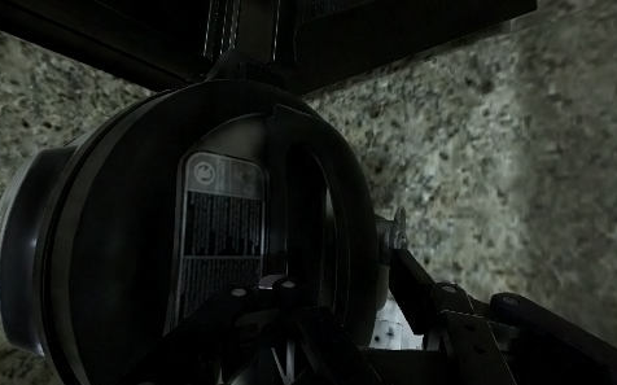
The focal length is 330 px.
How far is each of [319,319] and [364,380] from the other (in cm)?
2.3

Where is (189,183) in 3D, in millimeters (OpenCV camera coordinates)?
(-58, -4, 157)

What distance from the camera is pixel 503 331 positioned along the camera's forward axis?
0.385 feet

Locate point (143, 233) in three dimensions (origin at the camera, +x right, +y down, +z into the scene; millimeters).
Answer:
(-71, 18, 136)

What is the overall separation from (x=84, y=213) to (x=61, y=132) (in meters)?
0.240

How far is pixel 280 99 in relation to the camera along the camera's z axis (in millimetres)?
208

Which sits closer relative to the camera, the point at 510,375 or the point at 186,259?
the point at 510,375

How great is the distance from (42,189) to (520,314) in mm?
214

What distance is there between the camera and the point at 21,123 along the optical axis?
0.932 feet

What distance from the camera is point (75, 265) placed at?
12.7cm

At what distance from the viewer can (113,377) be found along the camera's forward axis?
13.0cm

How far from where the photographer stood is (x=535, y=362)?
11.6 cm

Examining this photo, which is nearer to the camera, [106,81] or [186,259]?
[186,259]

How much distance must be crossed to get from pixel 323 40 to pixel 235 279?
0.219 m

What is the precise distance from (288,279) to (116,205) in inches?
3.08

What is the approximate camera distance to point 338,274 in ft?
0.517

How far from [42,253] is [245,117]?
0.120m

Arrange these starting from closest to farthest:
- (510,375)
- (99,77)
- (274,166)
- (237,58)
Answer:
(510,375) < (274,166) < (237,58) < (99,77)

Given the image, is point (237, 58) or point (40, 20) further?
point (40, 20)

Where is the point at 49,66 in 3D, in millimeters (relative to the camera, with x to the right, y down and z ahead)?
(-250, -121, 304)

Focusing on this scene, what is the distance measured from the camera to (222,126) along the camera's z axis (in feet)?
0.579

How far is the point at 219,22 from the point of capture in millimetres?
374

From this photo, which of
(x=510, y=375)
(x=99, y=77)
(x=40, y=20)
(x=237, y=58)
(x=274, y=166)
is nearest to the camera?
(x=510, y=375)
